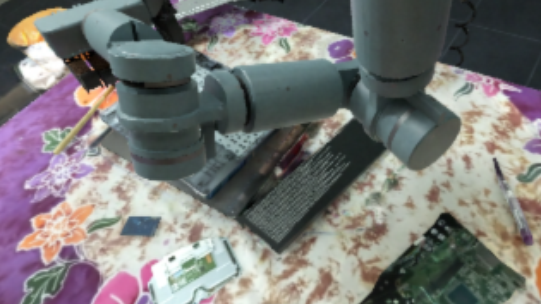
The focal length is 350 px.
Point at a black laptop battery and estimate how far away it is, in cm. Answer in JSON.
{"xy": [347, 152], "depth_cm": 54.6}
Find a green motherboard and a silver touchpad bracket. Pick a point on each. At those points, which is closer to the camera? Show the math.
Green motherboard: pixel (442, 297), depth ≈ 42.0 cm
Silver touchpad bracket: pixel (200, 258), depth ≈ 48.5 cm
Compare the depths: 42.0 < 48.5
Closer: green motherboard
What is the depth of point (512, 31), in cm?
181.5
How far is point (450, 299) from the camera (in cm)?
41.5
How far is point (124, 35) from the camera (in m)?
0.294
